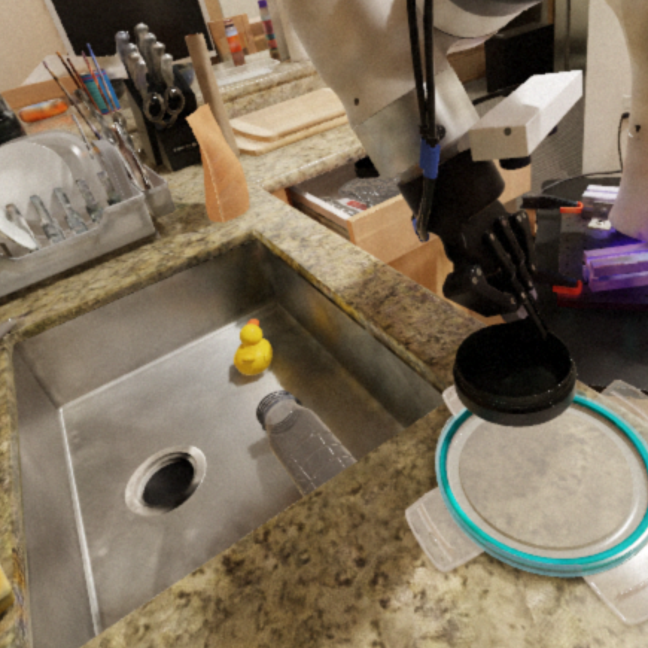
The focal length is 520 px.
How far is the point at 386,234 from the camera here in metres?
0.98

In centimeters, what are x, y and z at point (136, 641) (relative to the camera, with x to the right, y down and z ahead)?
(-12.7, 21.5, 39.1)

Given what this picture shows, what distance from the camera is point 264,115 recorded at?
138.6 cm

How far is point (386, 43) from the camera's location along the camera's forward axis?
1.095 feet

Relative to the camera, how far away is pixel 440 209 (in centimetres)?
37.7

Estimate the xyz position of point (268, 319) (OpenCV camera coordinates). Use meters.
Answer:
(-0.096, -0.012, 0.943)

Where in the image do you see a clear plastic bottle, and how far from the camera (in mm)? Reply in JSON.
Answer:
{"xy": [300, 453], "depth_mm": 606}

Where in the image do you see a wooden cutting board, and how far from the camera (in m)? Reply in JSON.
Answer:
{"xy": [326, 108], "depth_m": 1.315}

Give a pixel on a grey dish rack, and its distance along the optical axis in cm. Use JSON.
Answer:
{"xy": [8, 268], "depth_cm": 83.3}

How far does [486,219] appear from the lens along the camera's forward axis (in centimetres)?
40.3

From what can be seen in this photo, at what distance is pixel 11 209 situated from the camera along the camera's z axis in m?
0.89

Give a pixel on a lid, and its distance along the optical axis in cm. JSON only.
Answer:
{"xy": [492, 495], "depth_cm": 40.1}

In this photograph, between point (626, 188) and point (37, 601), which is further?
point (626, 188)

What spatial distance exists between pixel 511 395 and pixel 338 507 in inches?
6.47

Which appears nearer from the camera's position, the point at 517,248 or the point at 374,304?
the point at 517,248

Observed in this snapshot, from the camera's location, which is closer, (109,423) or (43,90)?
(109,423)

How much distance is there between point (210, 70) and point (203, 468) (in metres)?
0.83

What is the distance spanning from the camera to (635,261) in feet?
2.24

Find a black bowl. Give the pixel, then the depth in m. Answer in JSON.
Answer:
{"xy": [489, 383], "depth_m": 0.430}

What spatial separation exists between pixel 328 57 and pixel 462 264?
179 millimetres

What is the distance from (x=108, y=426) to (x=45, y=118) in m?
1.18

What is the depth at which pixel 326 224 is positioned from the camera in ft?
3.55
